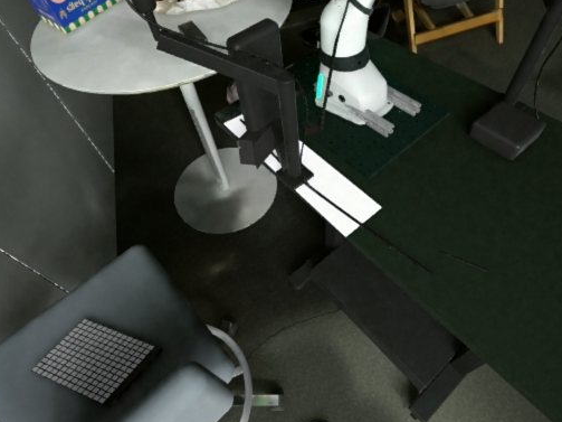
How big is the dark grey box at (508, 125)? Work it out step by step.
Real size ≈ 11.9 cm
Opposite edges: (493, 151), (518, 109)
Apparent size = √((518 − 493)² + (151 − 109)²) = 49 px
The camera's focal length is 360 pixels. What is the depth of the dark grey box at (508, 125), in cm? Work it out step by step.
Distance = focal length × real size / apparent size = 360 × 11.9 / 49 = 87.4 cm
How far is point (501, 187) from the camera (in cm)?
79.8
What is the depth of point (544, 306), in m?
0.65
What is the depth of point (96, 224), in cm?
182.6
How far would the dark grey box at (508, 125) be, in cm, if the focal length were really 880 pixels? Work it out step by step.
Distance = focal length × real size / apparent size = 880 × 11.9 / 49 = 213.7 cm
